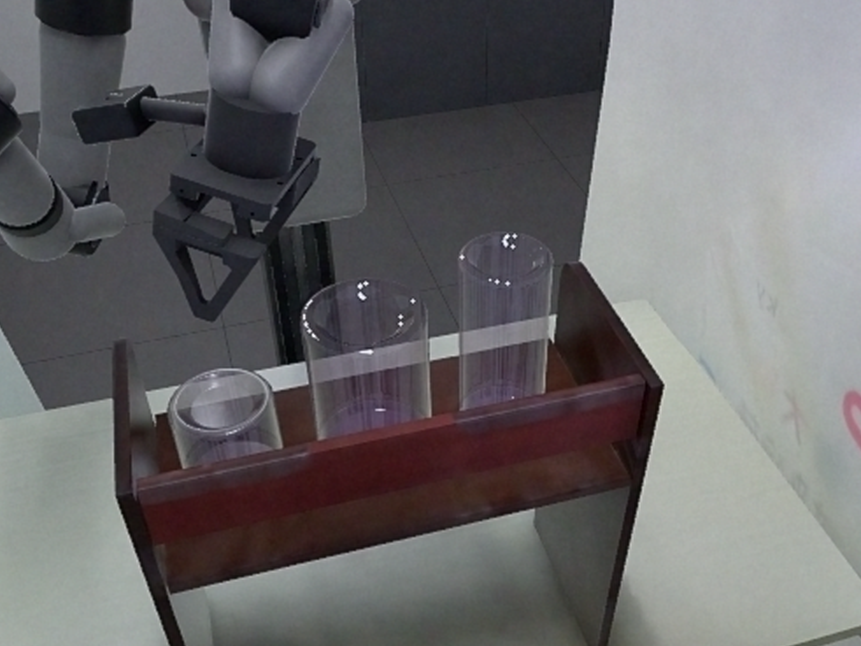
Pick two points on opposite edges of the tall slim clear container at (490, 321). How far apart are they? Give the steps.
True size ≈ 7.0 cm
Edge pixels: (458, 321), (548, 321)
Size in the image = 548 - 458 = 90 px
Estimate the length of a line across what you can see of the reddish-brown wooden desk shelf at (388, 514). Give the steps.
True size ≈ 39.6 cm
Edge pixels: (137, 557), (645, 471)
Size in the image = √((645 - 137)² + (557 - 471)²) = 515 px
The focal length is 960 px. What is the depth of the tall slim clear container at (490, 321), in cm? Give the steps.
Depth = focal length · true size / size in the image = 960 · 7.0 / 90 = 74.7 cm
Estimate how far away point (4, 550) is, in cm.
106.9
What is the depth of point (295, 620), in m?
1.002
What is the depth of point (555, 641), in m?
0.985
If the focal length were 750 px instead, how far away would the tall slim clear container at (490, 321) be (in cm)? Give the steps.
Depth = focal length · true size / size in the image = 750 · 7.0 / 90 = 58.3 cm
